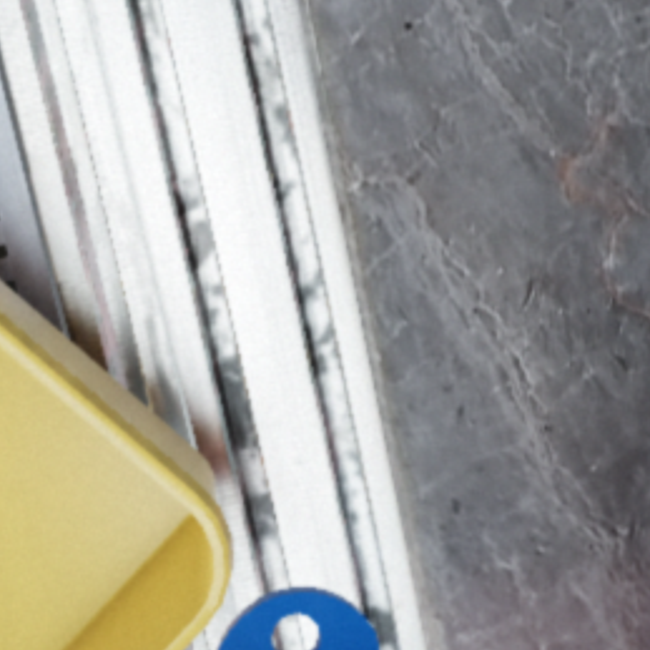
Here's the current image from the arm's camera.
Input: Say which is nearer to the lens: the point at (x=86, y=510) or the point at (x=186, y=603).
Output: point at (x=186, y=603)
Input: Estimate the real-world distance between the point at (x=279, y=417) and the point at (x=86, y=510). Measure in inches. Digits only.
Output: 2.6
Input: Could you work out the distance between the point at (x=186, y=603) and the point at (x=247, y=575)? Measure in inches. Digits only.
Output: 2.0
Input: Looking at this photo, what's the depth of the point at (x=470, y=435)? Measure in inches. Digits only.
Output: 9.5
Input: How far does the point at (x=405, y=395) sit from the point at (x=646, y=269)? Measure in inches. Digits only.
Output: 3.2
